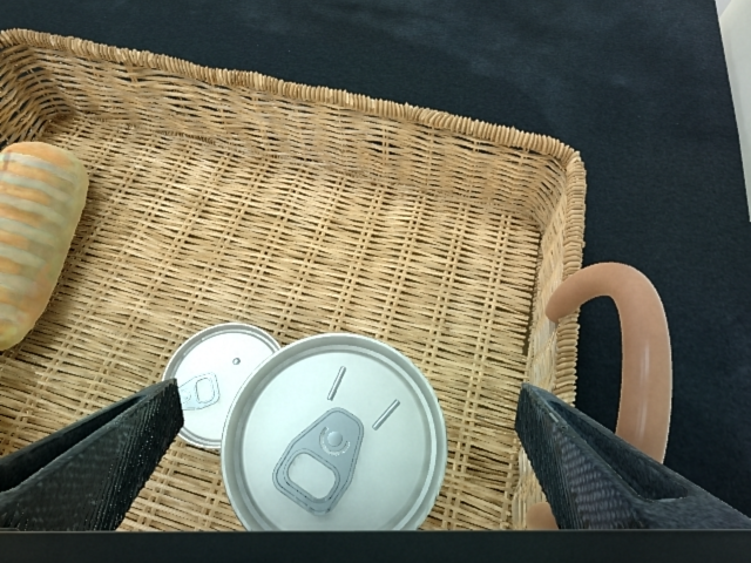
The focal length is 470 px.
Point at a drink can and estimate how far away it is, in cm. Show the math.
Location: (302, 442)
Endpoints: (222, 431), (447, 431)
Size in the image = 447 − 222 = 225 px
Real size ≈ 5.3 cm
Depth = focal length × real size / size in the image = 470 × 5.3 / 225 = 11.1 cm
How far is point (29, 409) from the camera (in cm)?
25.2
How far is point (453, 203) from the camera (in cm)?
31.9
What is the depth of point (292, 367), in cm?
12.1
